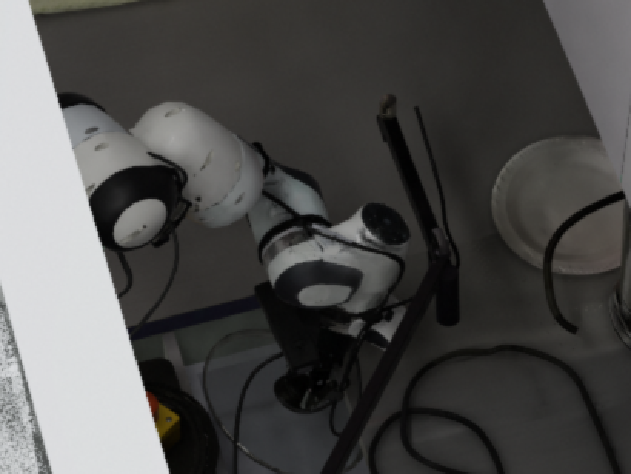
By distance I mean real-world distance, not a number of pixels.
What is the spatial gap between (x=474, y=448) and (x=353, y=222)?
0.400 m

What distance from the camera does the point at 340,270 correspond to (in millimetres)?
3503

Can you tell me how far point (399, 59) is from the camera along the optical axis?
406.8cm

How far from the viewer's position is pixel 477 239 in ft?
12.807

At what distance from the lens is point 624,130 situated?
3.286 m

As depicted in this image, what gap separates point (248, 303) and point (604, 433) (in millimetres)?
516

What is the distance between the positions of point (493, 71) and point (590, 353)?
47.6 cm

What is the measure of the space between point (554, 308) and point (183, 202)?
676 millimetres

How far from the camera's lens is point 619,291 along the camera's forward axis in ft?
12.538

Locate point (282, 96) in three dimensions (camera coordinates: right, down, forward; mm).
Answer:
(-47, -198, 4035)

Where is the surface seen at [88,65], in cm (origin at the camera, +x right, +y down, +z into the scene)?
(-32.2, -24.3, 406.7)

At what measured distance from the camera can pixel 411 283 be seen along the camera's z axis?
152.21 inches

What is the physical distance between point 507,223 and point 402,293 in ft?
0.577

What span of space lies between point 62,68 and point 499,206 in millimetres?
658

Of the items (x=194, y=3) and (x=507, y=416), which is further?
(x=194, y=3)

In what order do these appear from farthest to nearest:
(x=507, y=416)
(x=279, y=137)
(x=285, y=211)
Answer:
(x=279, y=137)
(x=507, y=416)
(x=285, y=211)

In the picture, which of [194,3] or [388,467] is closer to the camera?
[388,467]

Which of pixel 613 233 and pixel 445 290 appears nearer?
pixel 445 290

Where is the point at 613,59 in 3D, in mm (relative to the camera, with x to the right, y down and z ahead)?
(339, -202, 3254)

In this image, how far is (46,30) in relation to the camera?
4.102 metres

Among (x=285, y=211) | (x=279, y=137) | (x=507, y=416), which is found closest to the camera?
(x=285, y=211)

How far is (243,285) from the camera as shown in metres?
3.867

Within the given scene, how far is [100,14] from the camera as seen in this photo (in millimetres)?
4116
